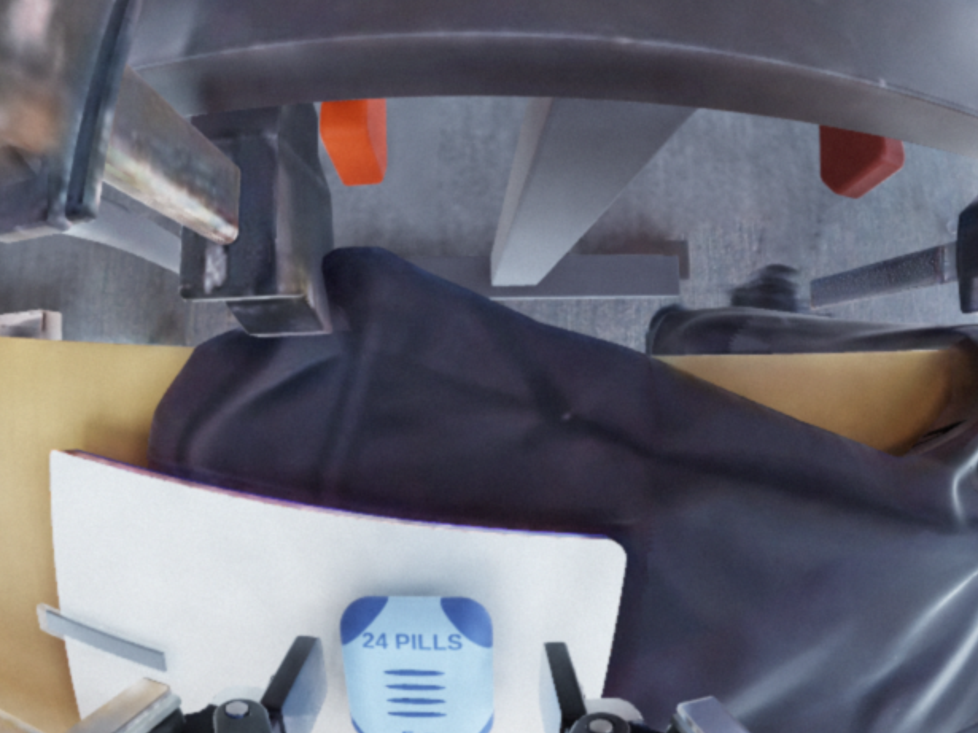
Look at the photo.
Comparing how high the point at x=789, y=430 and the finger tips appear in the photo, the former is higher.
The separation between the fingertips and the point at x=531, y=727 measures 2 inches.
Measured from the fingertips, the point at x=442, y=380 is 3 inches away.
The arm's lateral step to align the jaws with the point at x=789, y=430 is 4 inches right.
